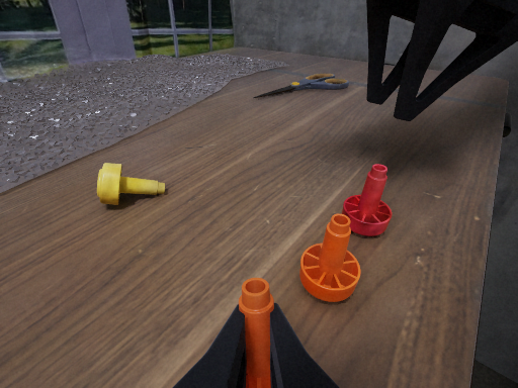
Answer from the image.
Please report the left/right offset of the orange toy near <328, 279> from the gripper. (Unit: centimetres) Spell it out. -> Four centimetres right.
Please report the left/right offset of the textured sheet near <94, 107> from the gripper. (Unit: centimetres) Spell it out. -> Twenty-four centimetres left.
Please report the left/right offset of the yellow toy near <114, 185> from the gripper. (Unit: centimetres) Spell it out. -> Eleven centimetres left.
Please report the left/right offset of the red toy near <372, 213> from the gripper. (Unit: centimetres) Spell it out. -> Eight centimetres right.
how much further does the gripper need to advance to be level with the yellow toy near <114, 185>
(Unit: centimetres) Spell it out. -> Eleven centimetres.
on the wrist cam picture how far up or down is the textured sheet near <94, 107> from where the fingers aim
(Unit: centimetres) Spell it out. -> Six centimetres up.
